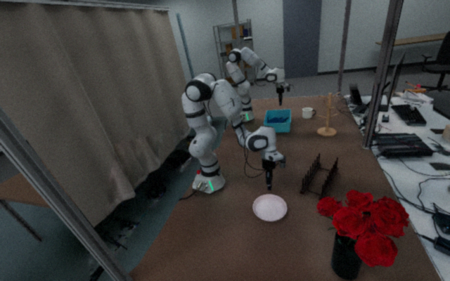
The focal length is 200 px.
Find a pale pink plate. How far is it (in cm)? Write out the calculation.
Pixel: (267, 206)
Opposite edges: (253, 207), (286, 207)
Size in the image = 286 - 253 = 33 px
Actual size: about 18.1 cm
Depth = focal length * actual size / size in the image = 200 * 18.1 / 33 = 109.7 cm
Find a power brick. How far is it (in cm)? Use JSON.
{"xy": [446, 226], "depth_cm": 82.1}
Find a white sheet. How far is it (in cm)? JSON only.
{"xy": [407, 96], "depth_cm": 194.0}
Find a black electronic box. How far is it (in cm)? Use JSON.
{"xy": [379, 136], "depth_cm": 142.7}
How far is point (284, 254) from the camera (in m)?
0.860
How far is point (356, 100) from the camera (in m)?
2.033
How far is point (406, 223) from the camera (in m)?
0.582
